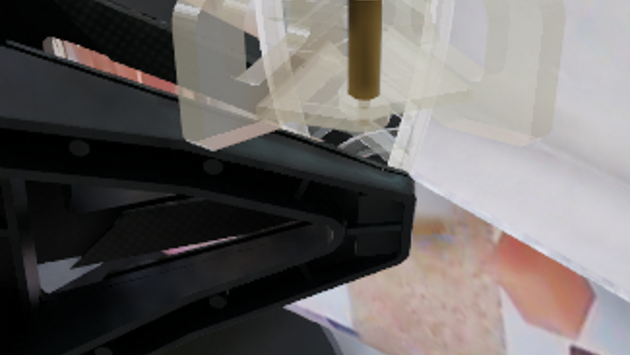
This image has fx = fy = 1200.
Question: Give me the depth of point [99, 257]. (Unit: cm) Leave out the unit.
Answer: 20.5

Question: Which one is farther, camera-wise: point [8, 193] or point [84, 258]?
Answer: point [84, 258]

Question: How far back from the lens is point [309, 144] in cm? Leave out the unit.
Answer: 17.1

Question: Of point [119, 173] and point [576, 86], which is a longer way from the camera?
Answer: point [576, 86]

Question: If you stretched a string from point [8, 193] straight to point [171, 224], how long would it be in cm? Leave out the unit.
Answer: 3.8

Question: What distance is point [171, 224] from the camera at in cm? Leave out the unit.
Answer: 19.9

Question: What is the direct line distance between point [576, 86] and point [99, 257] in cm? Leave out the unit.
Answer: 11.4

